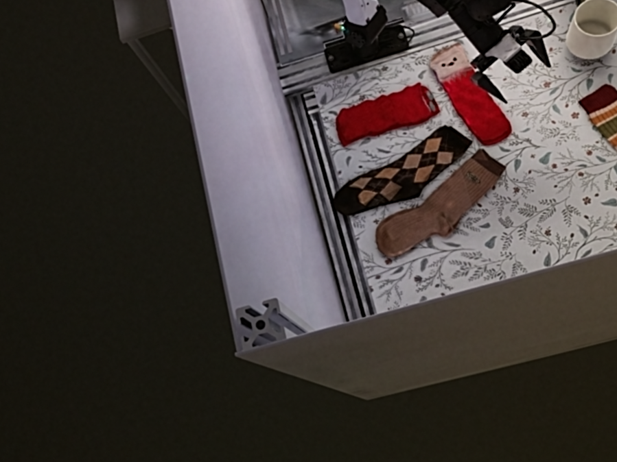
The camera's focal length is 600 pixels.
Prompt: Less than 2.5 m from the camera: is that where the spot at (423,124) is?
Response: yep

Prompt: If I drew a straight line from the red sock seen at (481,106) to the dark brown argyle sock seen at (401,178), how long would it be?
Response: 0.25 m

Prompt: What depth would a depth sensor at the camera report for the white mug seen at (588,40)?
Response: 1.29 m

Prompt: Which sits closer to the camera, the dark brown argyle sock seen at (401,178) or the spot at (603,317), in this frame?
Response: the spot at (603,317)

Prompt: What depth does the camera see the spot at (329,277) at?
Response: 1.30 m

